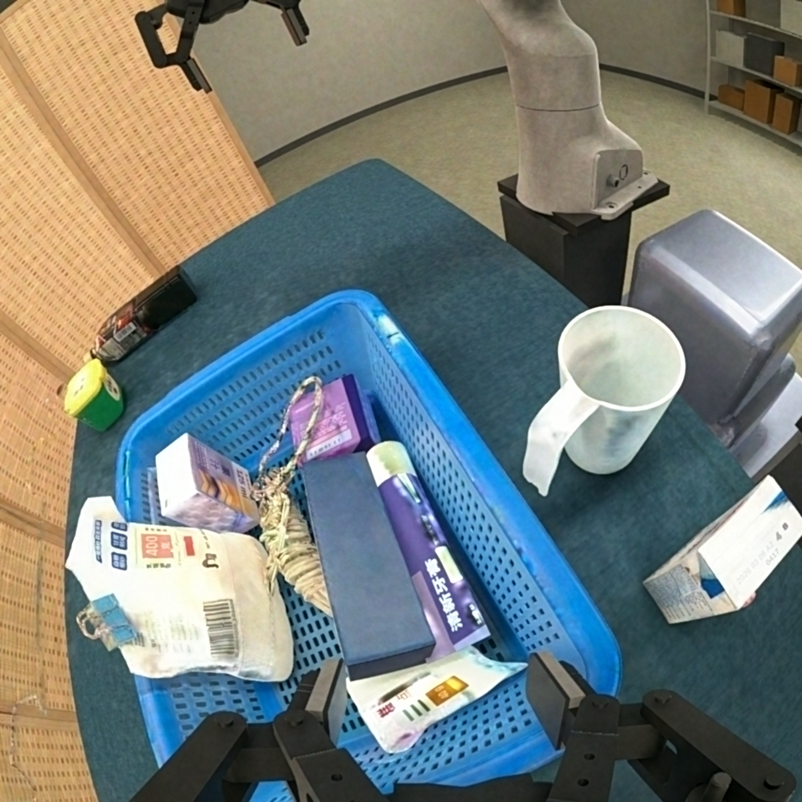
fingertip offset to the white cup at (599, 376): Right 0.137 metres; up 0.141 metres; forward 0.141 metres.
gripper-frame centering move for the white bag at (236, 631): Left 0.121 metres; down 0.034 metres.
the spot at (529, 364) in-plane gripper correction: Right 0.105 metres; up 0.166 metres.
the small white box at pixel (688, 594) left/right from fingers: Right 0.147 metres.
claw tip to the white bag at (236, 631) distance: 0.160 metres.
